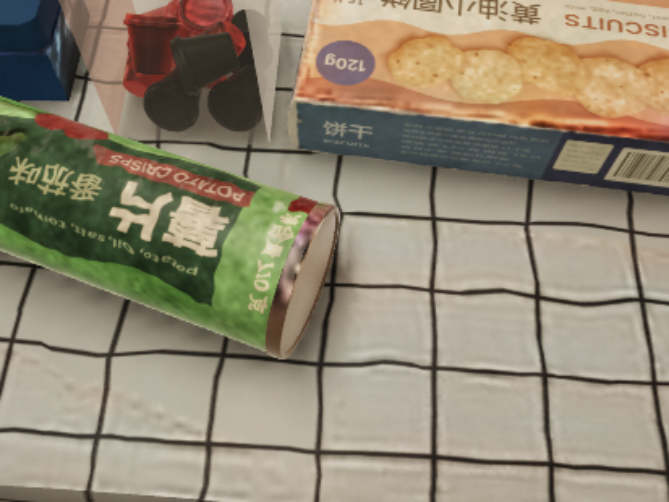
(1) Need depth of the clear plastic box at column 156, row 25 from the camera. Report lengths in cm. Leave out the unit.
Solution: 32.9
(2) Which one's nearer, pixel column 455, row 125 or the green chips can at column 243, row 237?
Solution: green chips can at column 243, row 237
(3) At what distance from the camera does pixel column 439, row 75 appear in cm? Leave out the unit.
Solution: 36.8
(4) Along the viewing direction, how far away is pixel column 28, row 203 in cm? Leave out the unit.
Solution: 31.8
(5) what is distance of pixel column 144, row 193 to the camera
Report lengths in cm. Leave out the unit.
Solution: 31.2
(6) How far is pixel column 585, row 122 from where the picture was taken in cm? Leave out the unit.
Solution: 35.7
